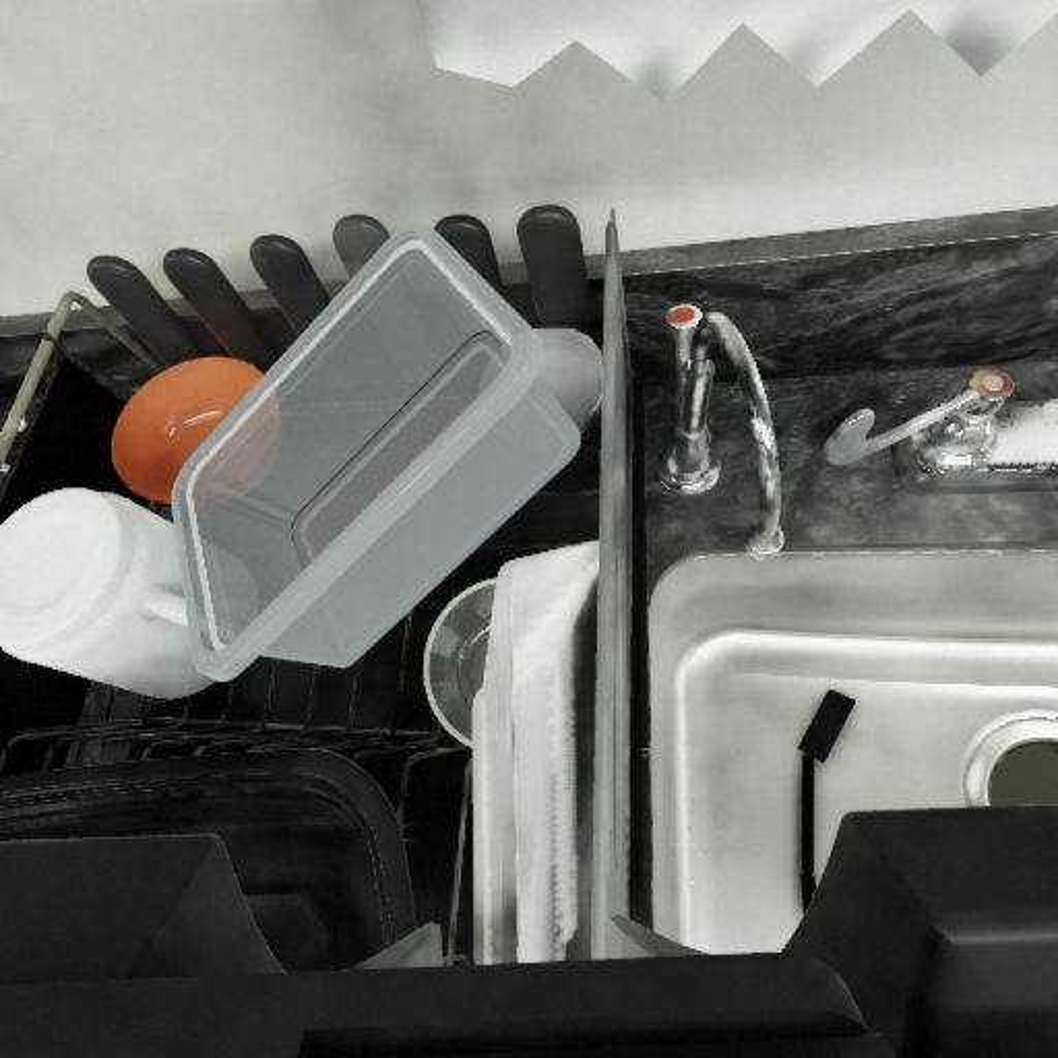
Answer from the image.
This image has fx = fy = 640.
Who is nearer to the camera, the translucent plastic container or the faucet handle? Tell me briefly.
Should be the translucent plastic container.
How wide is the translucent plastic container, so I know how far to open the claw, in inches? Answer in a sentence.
I'd estimate 7.0 in.
